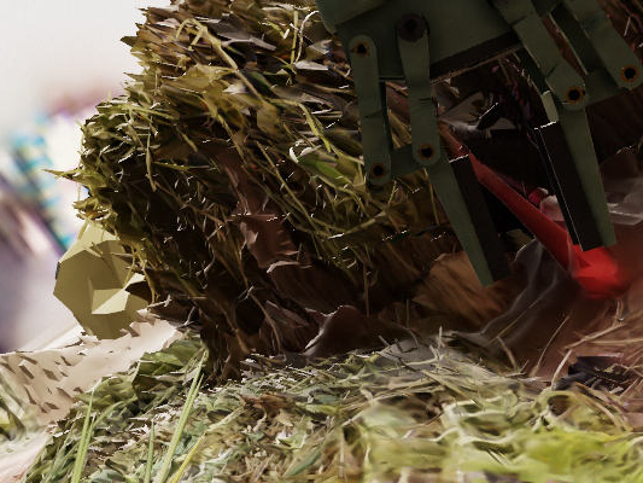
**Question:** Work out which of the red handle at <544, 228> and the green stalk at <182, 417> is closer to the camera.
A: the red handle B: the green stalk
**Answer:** B: the green stalk

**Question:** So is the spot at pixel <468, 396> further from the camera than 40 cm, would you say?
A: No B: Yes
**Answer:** B: Yes

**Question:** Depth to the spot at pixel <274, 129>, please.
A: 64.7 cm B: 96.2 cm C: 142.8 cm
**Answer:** B: 96.2 cm

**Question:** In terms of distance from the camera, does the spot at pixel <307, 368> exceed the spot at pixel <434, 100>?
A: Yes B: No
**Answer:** B: No

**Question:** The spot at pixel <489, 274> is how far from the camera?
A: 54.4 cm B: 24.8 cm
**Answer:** B: 24.8 cm

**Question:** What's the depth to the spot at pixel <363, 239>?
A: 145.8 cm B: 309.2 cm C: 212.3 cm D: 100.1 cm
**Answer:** D: 100.1 cm

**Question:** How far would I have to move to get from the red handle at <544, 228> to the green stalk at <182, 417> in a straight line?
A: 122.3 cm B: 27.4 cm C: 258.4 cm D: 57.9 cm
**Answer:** D: 57.9 cm

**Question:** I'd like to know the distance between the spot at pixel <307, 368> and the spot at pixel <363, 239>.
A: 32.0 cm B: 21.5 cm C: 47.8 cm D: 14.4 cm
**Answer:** B: 21.5 cm

